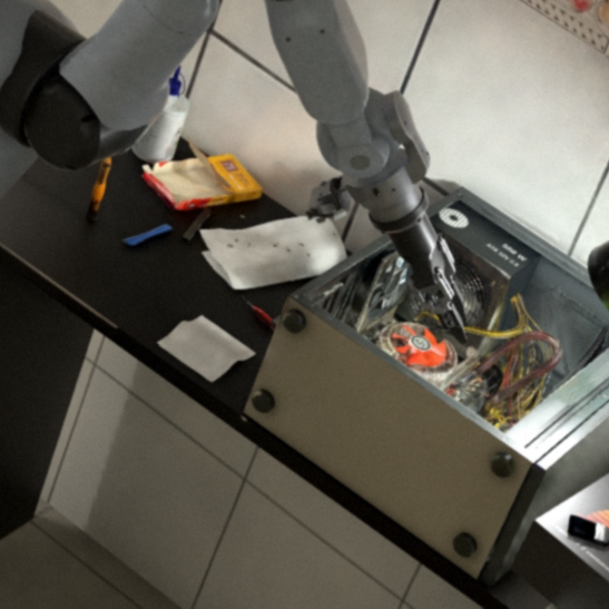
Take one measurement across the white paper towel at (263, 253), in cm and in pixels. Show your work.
Physical size ≈ 19.3 cm
Edges: (207, 261), (342, 243)
Apparent size = √((342 - 207)² + (261 - 243)²) = 136 px
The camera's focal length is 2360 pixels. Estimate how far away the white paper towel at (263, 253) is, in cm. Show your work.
Distance = focal length · physical size / apparent size = 2360 · 19.3 / 136 = 334.9 cm
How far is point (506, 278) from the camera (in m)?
3.013
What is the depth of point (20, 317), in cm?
331.3
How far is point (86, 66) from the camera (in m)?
2.469
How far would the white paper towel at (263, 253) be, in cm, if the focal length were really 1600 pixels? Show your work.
Distance = focal length · physical size / apparent size = 1600 · 19.3 / 136 = 227.1 cm
